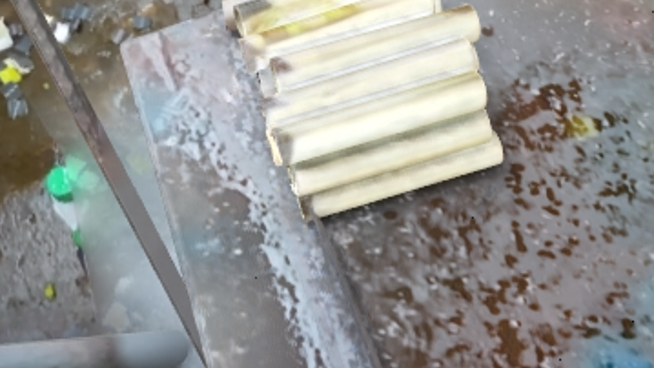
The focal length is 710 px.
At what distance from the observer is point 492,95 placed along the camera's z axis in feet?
1.57

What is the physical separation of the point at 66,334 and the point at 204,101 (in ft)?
2.81

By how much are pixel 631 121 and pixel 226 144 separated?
0.849 ft

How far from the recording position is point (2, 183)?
51.39 inches

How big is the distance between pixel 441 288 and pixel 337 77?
0.456ft

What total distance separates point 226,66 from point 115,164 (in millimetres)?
278

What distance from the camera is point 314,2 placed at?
455 mm

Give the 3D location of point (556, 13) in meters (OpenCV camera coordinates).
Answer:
(0.157, -0.118, 0.504)

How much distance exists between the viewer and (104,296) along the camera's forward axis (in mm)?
1216

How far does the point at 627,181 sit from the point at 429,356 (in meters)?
0.17

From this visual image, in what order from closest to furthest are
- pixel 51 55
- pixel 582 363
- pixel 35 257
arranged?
pixel 582 363 < pixel 51 55 < pixel 35 257

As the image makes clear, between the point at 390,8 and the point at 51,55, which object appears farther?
the point at 51,55

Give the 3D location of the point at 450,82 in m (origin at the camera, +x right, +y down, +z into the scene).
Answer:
(0.070, -0.058, 0.412)

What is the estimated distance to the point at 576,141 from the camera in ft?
1.53

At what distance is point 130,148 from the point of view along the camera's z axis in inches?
52.33

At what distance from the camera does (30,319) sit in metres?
1.20

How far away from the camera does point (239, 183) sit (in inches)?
18.08

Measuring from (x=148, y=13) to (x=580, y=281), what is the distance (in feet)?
4.01

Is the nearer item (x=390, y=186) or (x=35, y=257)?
(x=390, y=186)

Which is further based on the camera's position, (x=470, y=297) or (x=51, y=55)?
(x=51, y=55)

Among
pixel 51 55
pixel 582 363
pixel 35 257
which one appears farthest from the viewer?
pixel 35 257

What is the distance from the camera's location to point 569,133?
468mm

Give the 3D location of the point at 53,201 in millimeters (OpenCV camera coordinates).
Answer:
(-513, 33, 1289)
